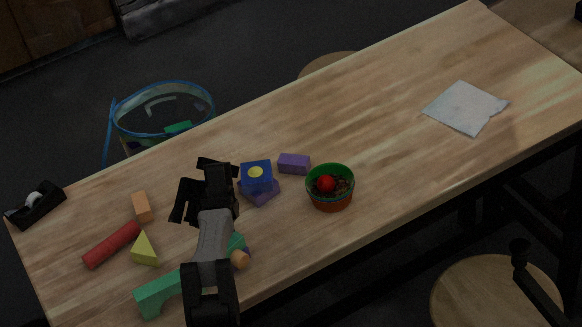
the purple block at pixel x=285, y=165 camera range:
2.17m
the red cylinder at pixel x=99, y=251 camera range:
2.04m
the yellow triangular block at pixel x=145, y=250 camera range:
2.02m
the spot at pixel x=195, y=194 camera range:
1.86m
the spot at pixel x=541, y=69 camera range:
2.35m
the spot at pixel x=519, y=296 camera range:
2.20m
the white paper sheet at pixel x=459, y=99 camera depth:
2.30m
the spot at pixel x=460, y=230 camera depth:
3.27m
